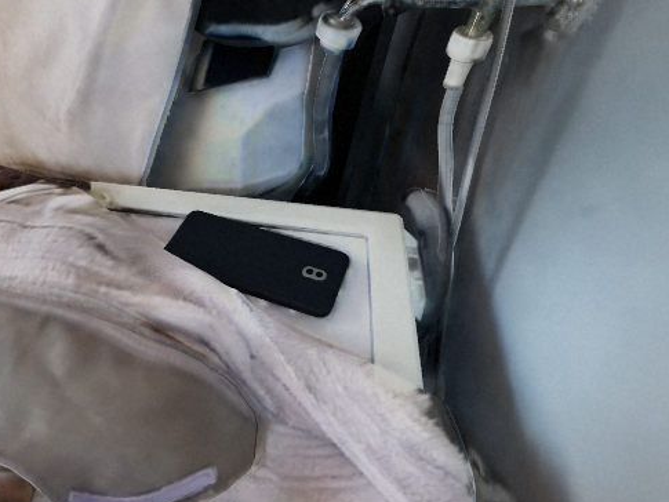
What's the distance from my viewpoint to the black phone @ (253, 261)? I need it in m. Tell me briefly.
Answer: Maybe 0.349 meters.
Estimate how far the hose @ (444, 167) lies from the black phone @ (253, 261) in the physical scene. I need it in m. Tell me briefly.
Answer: About 0.210 meters.
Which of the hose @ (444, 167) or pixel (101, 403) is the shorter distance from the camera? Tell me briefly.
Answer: Pixel (101, 403), by the look of it.
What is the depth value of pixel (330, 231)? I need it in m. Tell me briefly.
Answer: Estimated at 0.398 meters.
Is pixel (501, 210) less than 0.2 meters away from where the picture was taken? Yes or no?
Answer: No.
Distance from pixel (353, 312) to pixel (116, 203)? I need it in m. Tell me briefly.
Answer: Somewhere around 0.240 meters.
